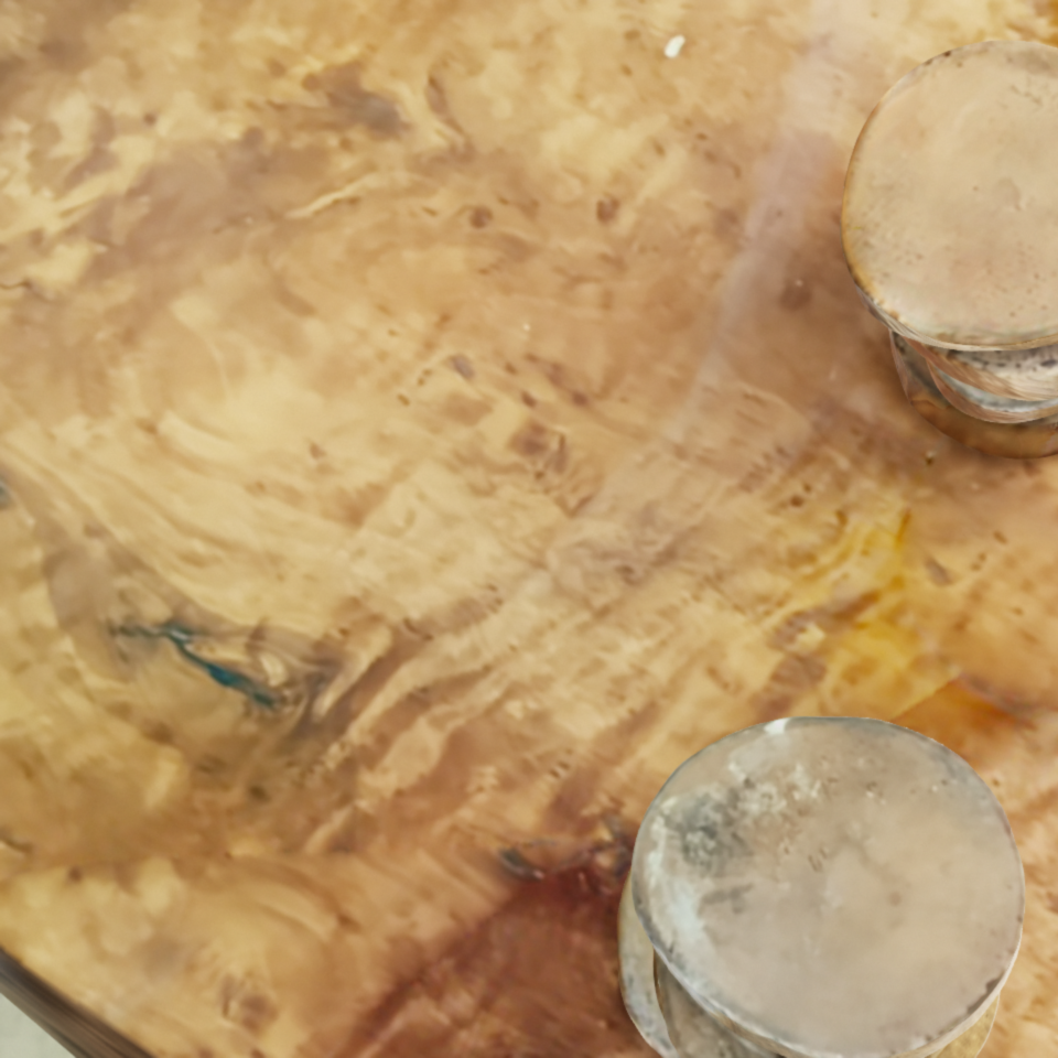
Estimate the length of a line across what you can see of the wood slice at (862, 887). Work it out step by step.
Real size ≈ 8.0 cm
Endpoints: (631, 887), (1024, 887)
Size in pixels = 1024 − 631 = 393 px
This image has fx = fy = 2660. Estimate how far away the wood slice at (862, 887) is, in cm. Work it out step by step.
Distance from the camera = focal length × real size ÷ size in pixels = 2660 × 8.0 ÷ 393 = 54.1 cm
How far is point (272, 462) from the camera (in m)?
0.677
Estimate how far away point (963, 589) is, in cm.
63.5
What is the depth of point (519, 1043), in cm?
62.4
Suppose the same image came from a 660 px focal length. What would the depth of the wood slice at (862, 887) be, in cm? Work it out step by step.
Distance from the camera = focal length × real size ÷ size in pixels = 660 × 8.0 ÷ 393 = 13.4 cm
